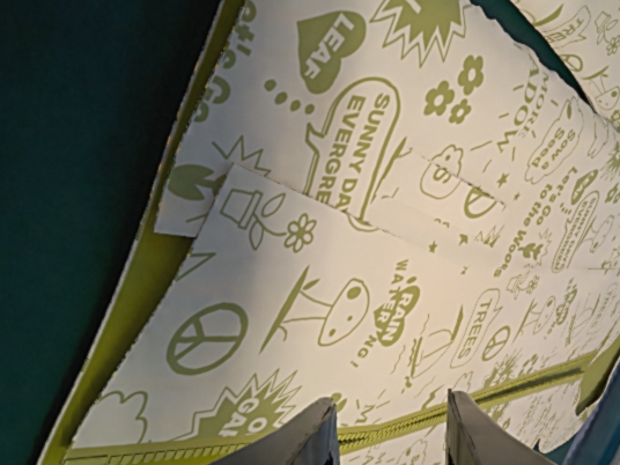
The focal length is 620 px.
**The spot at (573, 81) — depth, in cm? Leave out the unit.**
32.7

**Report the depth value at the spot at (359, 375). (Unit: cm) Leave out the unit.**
28.3

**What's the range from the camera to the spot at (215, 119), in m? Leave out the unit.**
0.174

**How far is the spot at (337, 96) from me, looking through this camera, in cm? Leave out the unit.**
19.5

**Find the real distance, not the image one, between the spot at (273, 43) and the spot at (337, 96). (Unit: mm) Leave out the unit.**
31

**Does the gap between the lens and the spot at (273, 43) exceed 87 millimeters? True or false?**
True

